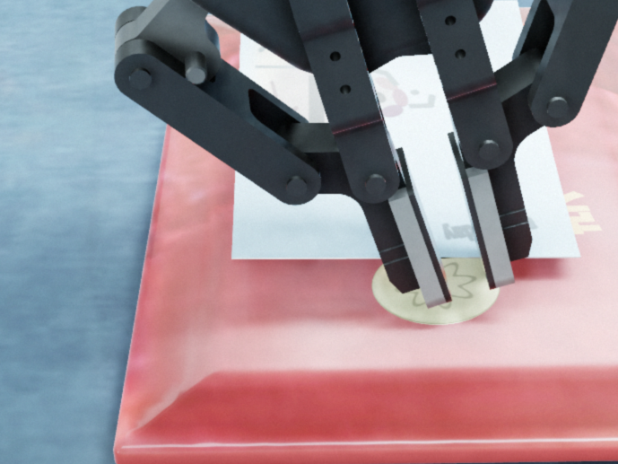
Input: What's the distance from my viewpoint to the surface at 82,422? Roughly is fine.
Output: Approx. 42 centimetres
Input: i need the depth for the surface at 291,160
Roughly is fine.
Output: Approx. 39 centimetres
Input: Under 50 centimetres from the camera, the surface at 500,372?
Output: Yep
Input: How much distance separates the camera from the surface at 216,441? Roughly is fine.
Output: Approx. 40 centimetres
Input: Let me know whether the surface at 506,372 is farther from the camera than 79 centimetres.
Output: Nope
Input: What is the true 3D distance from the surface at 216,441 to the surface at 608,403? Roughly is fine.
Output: Approx. 10 centimetres
